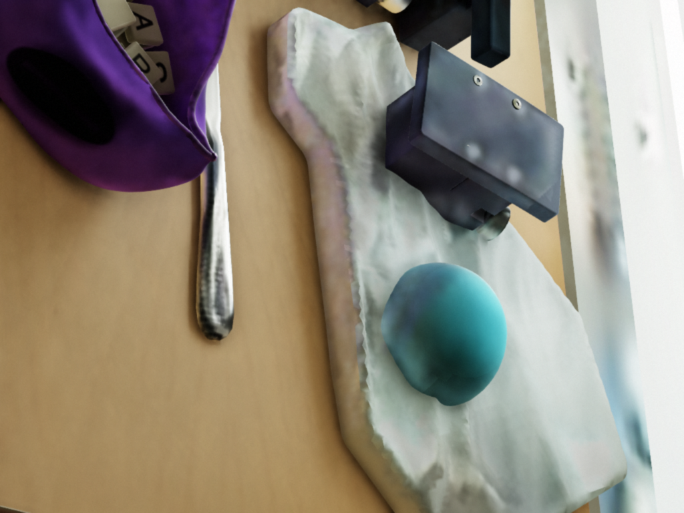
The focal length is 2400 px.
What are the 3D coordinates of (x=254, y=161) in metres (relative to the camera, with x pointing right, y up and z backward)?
(-0.039, 0.043, -1.072)

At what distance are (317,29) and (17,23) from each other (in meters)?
0.183

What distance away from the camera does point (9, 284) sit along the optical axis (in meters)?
0.948

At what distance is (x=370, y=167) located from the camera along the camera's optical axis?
3.580 ft

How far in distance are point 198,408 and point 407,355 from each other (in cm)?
10.8

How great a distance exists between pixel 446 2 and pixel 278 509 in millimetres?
286

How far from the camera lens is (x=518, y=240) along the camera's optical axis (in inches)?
45.51

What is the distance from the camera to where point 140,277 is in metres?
0.998

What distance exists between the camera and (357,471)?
3.408ft

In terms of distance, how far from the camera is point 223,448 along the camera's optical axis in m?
0.991

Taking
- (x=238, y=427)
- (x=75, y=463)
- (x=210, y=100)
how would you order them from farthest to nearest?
1. (x=210, y=100)
2. (x=238, y=427)
3. (x=75, y=463)

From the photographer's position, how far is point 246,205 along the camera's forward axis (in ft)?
3.470

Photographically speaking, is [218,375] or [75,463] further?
[218,375]

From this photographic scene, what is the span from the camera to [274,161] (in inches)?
42.58

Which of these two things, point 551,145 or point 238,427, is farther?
point 551,145

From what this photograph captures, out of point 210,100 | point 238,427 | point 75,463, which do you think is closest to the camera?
point 75,463

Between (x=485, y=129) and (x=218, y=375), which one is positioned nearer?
(x=218, y=375)

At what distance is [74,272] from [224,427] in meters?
0.091

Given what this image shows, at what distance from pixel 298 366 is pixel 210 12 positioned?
158 millimetres

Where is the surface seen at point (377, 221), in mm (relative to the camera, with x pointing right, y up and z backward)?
(16, 16, -1074)

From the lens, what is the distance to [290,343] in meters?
1.042

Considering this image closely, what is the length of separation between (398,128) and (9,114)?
20.2 cm

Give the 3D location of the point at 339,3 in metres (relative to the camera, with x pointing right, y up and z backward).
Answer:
(-0.001, 0.122, -1.157)
